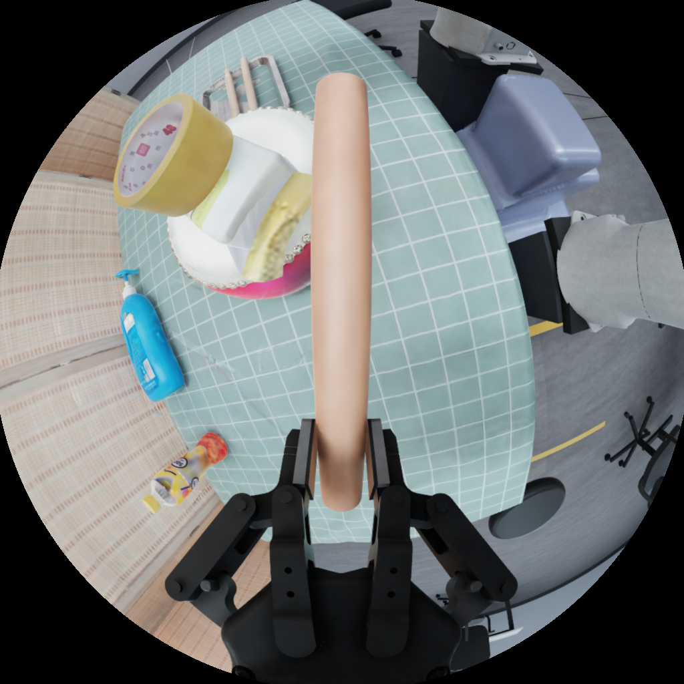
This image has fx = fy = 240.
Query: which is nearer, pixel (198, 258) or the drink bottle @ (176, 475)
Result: pixel (198, 258)
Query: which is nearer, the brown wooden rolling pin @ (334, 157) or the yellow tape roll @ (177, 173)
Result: the brown wooden rolling pin
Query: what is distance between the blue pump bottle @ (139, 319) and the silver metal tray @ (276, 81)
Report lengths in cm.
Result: about 51.1 centimetres
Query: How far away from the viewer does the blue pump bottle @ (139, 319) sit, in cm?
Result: about 34.5 centimetres
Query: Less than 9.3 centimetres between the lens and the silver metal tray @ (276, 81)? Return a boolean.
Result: false
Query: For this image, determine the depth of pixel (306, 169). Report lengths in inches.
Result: about 6.7 inches
